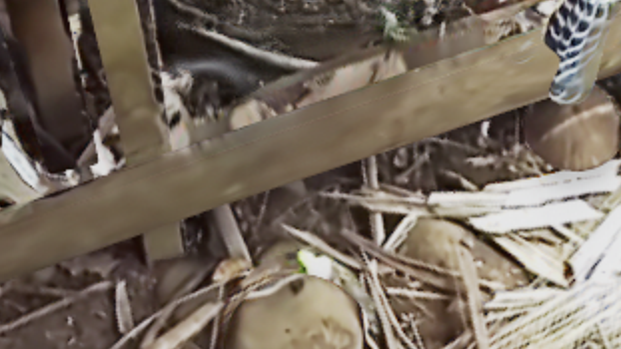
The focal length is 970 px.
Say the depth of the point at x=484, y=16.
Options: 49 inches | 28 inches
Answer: 49 inches
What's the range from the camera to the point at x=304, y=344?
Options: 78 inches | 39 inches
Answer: 39 inches
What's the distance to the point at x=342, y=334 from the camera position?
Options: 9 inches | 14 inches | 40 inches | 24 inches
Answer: 40 inches
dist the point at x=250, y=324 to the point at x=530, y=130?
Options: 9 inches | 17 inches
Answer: 17 inches
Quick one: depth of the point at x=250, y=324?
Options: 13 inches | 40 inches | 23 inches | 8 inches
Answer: 40 inches
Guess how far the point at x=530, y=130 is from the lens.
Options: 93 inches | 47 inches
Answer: 47 inches
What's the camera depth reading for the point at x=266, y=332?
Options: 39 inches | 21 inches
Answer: 39 inches
